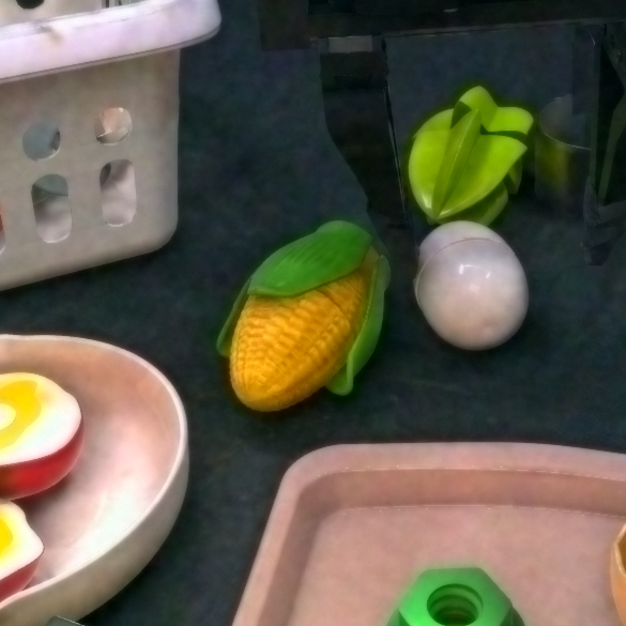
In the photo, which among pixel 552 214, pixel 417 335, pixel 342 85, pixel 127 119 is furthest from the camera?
pixel 127 119

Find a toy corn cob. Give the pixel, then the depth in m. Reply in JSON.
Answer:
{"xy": [301, 269], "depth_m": 0.419}

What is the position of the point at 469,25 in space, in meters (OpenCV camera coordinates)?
(0.047, -0.087, 0.373)

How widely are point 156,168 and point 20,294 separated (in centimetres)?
7.4

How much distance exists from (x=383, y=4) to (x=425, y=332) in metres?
0.141

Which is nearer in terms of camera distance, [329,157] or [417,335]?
[417,335]

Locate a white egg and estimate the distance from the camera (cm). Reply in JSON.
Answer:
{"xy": [463, 286], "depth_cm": 42.2}

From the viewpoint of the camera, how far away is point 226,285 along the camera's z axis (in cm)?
49.5

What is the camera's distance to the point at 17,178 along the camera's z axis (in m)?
0.464

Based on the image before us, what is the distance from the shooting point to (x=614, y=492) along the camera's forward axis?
370mm

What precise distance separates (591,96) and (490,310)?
161 millimetres

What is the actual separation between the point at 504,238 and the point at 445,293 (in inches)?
3.63

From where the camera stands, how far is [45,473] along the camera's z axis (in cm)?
37.9

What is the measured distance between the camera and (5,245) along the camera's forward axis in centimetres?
48.0

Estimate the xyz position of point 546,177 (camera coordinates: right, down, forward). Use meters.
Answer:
(0.097, -0.057, 0.517)

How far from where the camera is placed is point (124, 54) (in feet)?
1.408

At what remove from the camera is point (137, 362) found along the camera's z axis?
0.403m

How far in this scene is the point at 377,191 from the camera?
1.330 feet
